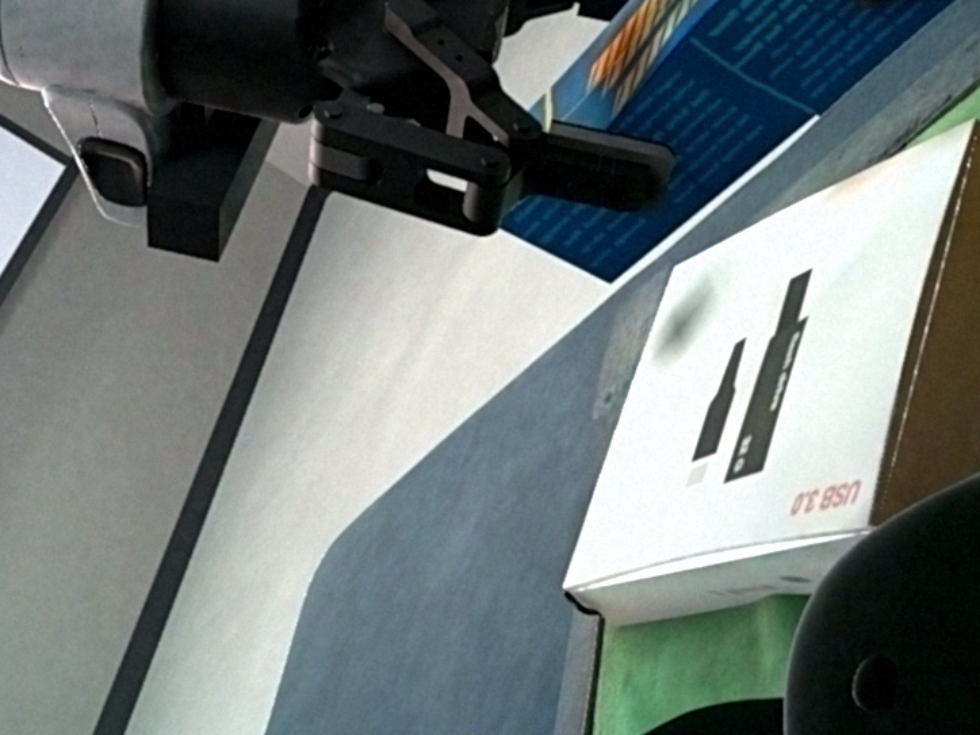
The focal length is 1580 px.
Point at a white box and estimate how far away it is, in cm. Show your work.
Location: (773, 417)
Edge pixels: (751, 602), (906, 150)
Apparent span = sqrt((906 - 751)^2 + (602 - 150)^2) = 478 px
True span: about 18.6 cm
Depth = focal length * true span / apparent span = 1580 * 18.6 / 478 = 61.5 cm
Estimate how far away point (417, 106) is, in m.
0.49
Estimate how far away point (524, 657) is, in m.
0.76
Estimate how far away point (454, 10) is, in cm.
50.0
